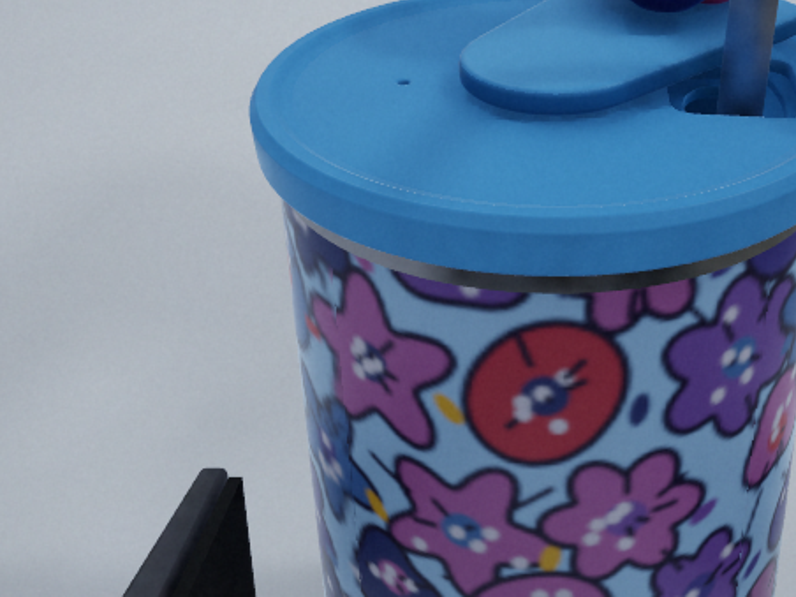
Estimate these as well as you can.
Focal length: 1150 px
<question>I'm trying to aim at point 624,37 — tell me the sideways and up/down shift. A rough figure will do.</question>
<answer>right by 1 cm, up by 8 cm</answer>
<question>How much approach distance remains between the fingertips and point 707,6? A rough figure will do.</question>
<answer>roughly 2 cm</answer>
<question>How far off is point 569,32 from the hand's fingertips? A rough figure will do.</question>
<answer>roughly 8 cm</answer>
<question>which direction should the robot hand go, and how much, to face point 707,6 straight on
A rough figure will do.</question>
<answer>right by 2 cm, up by 8 cm</answer>
